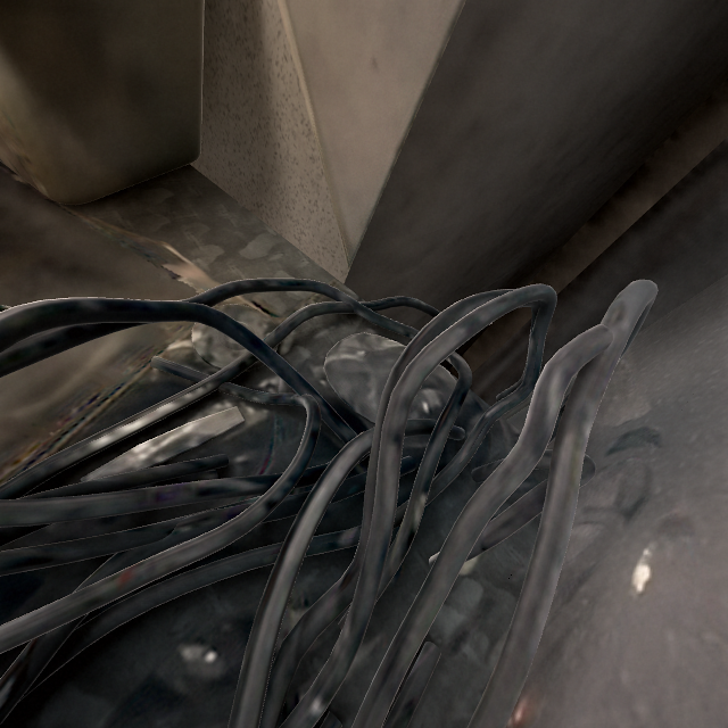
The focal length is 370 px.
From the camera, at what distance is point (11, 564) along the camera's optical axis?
0.10m

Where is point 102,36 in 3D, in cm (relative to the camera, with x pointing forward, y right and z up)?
(19.3, -13.6, 17.0)

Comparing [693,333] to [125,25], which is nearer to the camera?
[125,25]

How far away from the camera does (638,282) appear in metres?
0.13

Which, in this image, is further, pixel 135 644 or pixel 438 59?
pixel 438 59

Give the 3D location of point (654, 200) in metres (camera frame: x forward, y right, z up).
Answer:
(0.822, 0.644, 0.362)

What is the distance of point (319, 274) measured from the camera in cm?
27.9

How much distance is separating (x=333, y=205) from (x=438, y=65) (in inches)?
4.38

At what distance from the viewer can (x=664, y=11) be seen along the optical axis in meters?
0.30

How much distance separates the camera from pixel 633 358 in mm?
316

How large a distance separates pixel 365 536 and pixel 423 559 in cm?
7.5

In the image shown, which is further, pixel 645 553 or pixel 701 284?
pixel 701 284

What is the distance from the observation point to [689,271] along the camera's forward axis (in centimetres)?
35.7

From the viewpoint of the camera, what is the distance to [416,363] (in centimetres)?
11.8

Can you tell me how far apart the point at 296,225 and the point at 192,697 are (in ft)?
0.97

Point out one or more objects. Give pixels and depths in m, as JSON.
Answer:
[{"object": "pale grey tapered strip", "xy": [141, 460], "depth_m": 0.172}, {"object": "cable coil", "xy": [569, 466], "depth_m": 0.113}]

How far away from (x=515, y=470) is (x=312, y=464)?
11.6cm

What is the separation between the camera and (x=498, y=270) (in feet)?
2.22
